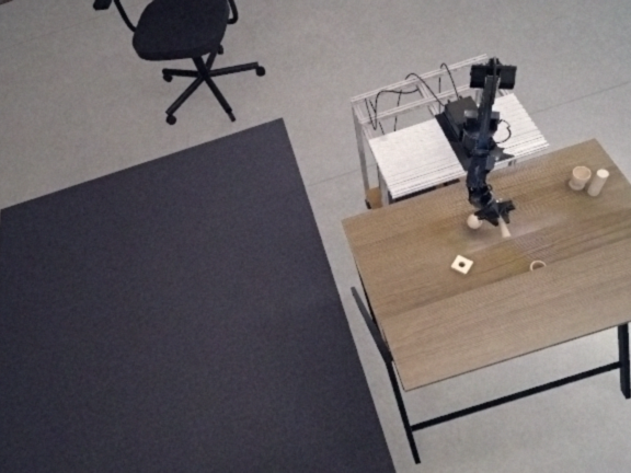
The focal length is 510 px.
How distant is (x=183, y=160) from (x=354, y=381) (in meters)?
1.512

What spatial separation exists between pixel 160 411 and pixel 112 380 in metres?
0.278

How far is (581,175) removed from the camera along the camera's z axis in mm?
1443

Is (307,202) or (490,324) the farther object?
(307,202)

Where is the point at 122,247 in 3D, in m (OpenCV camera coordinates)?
(-0.965, 0.057, 2.533)

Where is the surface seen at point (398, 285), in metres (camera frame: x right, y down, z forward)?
(0.228, 0.135, 1.411)

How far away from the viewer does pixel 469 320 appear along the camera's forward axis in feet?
3.911

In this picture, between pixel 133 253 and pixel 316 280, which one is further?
pixel 133 253

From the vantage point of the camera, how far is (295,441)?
1.934m

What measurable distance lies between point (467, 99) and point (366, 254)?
1.990 ft

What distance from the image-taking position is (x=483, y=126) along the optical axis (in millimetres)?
1254

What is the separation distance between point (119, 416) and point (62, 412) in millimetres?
268

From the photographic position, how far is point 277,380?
6.771 ft

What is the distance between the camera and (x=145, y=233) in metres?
2.553

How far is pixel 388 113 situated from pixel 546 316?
87.6 centimetres

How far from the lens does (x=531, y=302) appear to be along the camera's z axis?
3.897 feet

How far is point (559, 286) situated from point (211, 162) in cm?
195.5

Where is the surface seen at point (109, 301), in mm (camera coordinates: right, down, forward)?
(-972, 307, 2389)

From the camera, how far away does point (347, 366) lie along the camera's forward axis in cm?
204.5

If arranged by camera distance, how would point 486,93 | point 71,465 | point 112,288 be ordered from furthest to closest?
point 112,288 → point 71,465 → point 486,93

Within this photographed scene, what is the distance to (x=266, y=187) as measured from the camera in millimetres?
2567

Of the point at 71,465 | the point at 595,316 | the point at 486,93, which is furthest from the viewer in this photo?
the point at 71,465

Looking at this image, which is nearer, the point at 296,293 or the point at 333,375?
the point at 333,375
